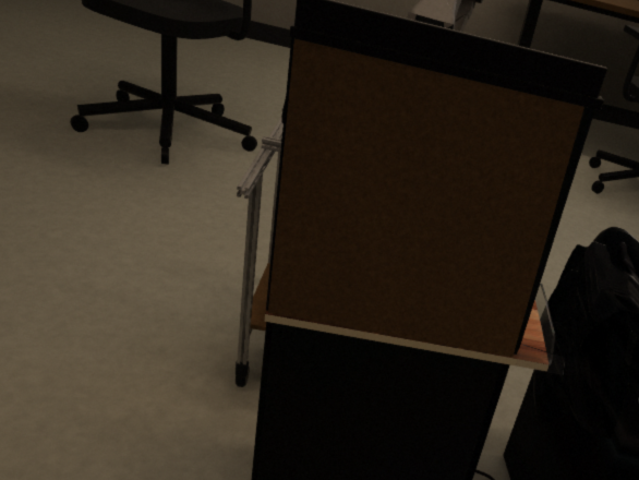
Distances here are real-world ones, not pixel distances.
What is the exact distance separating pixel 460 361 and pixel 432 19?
0.482 m

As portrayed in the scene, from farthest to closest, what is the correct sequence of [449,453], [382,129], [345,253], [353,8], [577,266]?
[577,266] → [449,453] → [345,253] → [382,129] → [353,8]

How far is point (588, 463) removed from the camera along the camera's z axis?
1.097 metres

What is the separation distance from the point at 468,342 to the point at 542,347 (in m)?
0.123

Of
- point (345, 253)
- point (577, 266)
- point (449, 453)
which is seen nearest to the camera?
point (345, 253)

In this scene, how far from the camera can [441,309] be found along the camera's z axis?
36.09 inches

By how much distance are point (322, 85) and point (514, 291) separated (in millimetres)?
347

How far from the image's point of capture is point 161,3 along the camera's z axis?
8.729ft

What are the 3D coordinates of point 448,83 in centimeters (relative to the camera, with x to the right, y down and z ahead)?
(14.3, -17.3, 78.8)

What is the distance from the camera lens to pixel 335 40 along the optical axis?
2.582ft

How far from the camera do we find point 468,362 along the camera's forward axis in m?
0.949

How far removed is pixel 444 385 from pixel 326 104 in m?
0.420

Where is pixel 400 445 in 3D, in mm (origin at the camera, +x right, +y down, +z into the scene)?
(118, 311, 1033)

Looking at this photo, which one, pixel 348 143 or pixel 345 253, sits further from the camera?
pixel 345 253

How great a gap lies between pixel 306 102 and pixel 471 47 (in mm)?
192

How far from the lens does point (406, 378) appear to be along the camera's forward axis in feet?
3.199

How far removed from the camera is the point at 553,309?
1230 mm

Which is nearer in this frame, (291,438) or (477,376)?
(477,376)

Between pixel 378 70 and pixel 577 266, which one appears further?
pixel 577 266

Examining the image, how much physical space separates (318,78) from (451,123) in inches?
6.08

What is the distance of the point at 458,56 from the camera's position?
0.771 m

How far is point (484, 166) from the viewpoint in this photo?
822 mm

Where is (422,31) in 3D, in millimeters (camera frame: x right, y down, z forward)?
(110, -220, 767)
